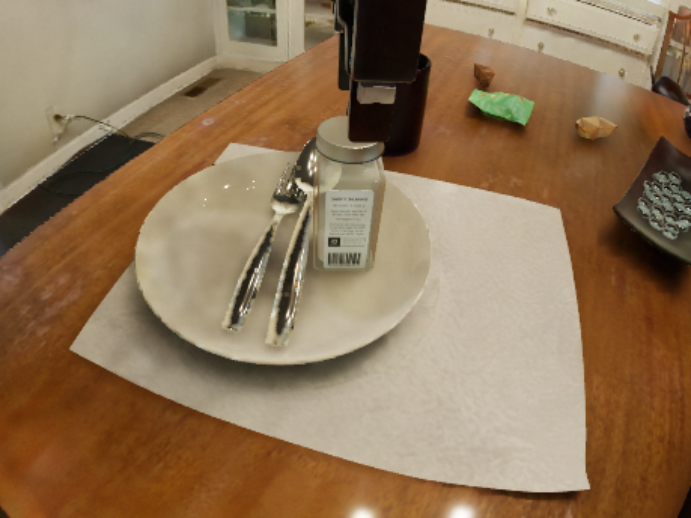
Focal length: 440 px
Estimate the real-world distance between the square glass spice jar seen at (342, 226) and pixel (541, 137). Measure in mm. Answer in a sentence. -> The estimated distance from pixel (541, 137) to the square glass spice jar seen at (342, 226) is 357 millimetres.
What depth does the camera see the fork seen at (244, 282) at, in mm? Answer in a sentence. -> Along the camera's viewing axis, the fork seen at (244, 282) is 300 millimetres out.
If I'm looking through this camera, how far away is pixel (405, 234), in mm? Answer in a sentence. -> In camera coordinates, pixel (405, 234) has a depth of 343 millimetres.
Which is closer to where the photo was taken from, the green packet seen at (509, 104) or the silver spoon seen at (298, 250)? Answer in a sentence. -> Checking the green packet seen at (509, 104) against the silver spoon seen at (298, 250), the one with less depth is the silver spoon.
Can you measure the fork seen at (244, 282) to the silver spoon seen at (298, 250), in mm? Answer in a sentence. -> The distance from the fork seen at (244, 282) to the silver spoon seen at (298, 250) is 44 millimetres.
Distance of the square glass spice jar seen at (342, 226) from the lens, in mm? Answer in a sentence. -> As far as I can tell, the square glass spice jar seen at (342, 226) is 290 millimetres from the camera.
Which is nearest the camera out of pixel (476, 365) and pixel (244, 124)? Answer in a sentence. -> Depth-wise, of pixel (476, 365) and pixel (244, 124), the nearer is pixel (476, 365).
